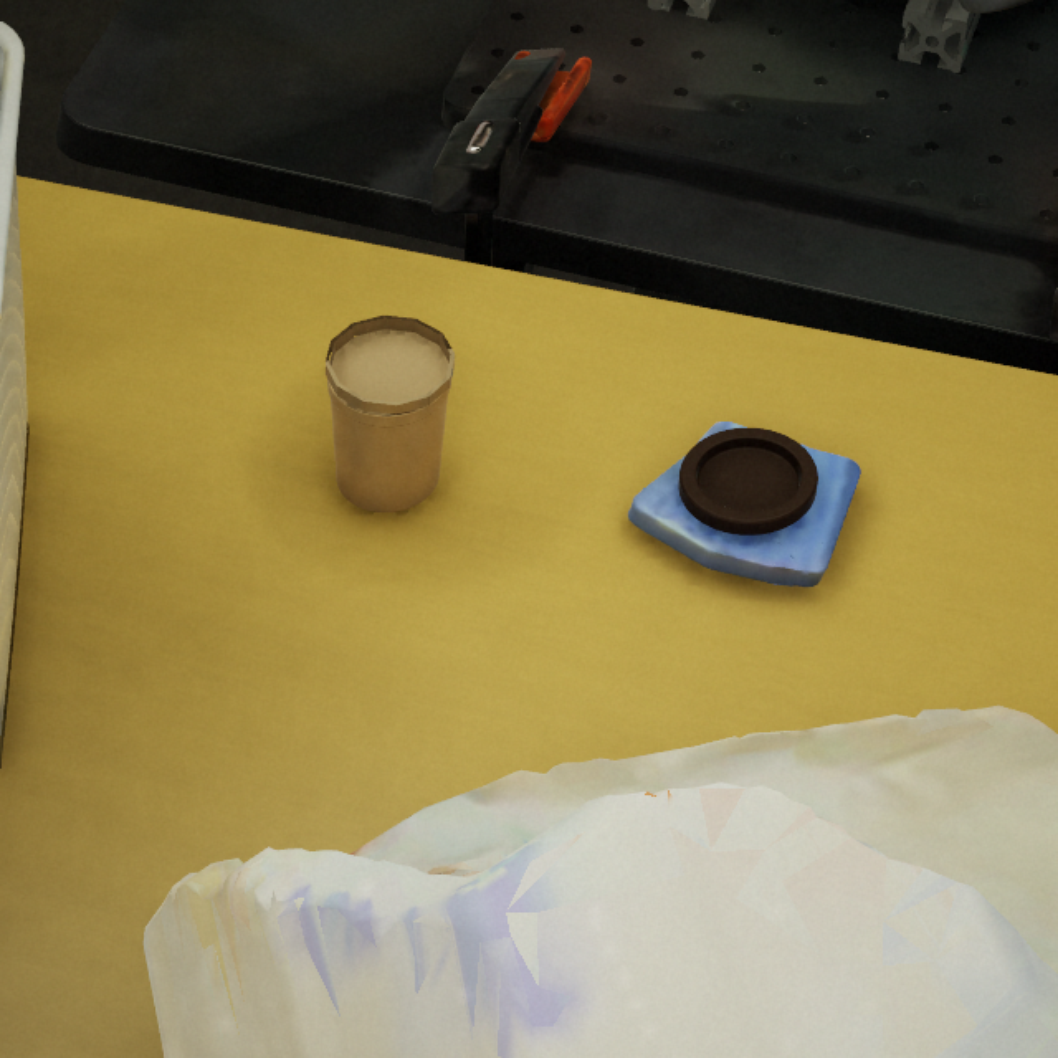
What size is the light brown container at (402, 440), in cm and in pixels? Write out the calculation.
Actual span ~ 6.6 cm
Edge pixels: (390, 316), (390, 512)
Span in pixels = 512 - 316 = 196 px
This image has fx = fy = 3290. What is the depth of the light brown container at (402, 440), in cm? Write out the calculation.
Distance = focal length * actual span / span in pixels = 3290 * 6.6 / 196 = 110.8 cm
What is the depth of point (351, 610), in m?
1.076
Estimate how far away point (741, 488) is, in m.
1.098
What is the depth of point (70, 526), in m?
1.100
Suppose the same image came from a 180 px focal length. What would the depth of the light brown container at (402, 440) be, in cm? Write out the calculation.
Distance = focal length * actual span / span in pixels = 180 * 6.6 / 196 = 6.1 cm
